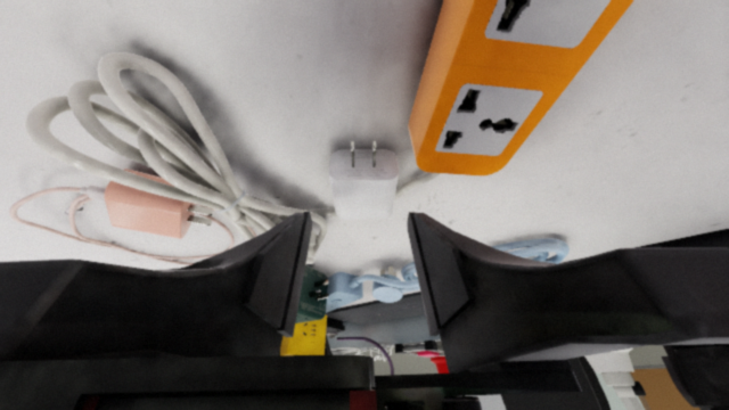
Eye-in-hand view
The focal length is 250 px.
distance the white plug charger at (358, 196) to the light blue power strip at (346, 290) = 198mm
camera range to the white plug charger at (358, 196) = 157mm
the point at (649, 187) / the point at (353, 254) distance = 267mm
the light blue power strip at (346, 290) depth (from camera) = 316mm
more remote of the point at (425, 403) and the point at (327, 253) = the point at (327, 253)
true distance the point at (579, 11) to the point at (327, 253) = 263mm
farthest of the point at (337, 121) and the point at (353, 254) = the point at (353, 254)
